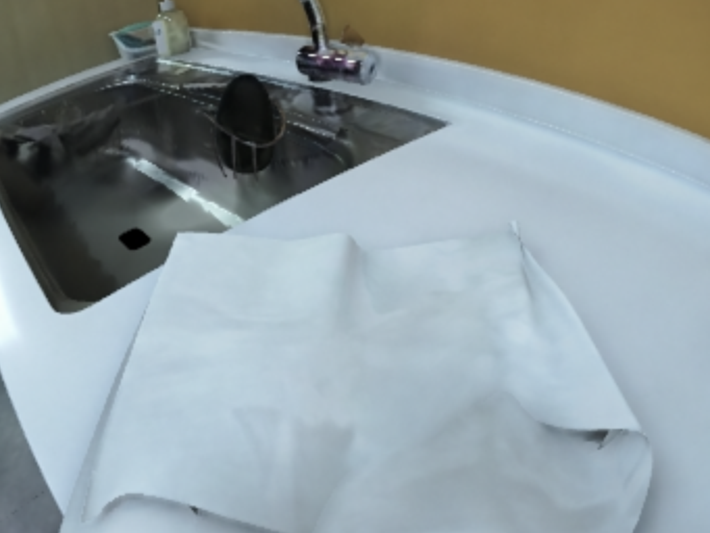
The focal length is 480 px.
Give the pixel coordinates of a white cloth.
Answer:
(338, 371)

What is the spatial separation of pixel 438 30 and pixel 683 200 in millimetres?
394

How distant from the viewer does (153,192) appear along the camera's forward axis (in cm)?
88.8

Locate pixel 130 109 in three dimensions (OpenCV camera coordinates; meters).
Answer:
(-0.505, -0.356, 0.971)

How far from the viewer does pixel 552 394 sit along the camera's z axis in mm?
224

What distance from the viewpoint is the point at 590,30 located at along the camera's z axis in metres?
0.465

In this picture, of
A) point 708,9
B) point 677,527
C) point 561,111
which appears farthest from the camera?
point 561,111

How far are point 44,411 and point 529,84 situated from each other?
23.15 inches

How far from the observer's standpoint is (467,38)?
1.922ft

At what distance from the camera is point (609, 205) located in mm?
396

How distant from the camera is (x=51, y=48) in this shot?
90.6 centimetres

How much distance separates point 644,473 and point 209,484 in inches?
7.43

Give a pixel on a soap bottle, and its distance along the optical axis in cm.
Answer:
[178,32], 95.2 cm

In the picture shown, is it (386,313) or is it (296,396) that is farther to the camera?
(386,313)

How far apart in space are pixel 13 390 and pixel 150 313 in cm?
10.9

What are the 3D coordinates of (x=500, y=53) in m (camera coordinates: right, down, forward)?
(0.186, -0.276, 0.563)

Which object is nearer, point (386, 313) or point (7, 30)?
point (386, 313)

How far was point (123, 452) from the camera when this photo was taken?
202mm

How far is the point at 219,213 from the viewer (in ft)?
2.602
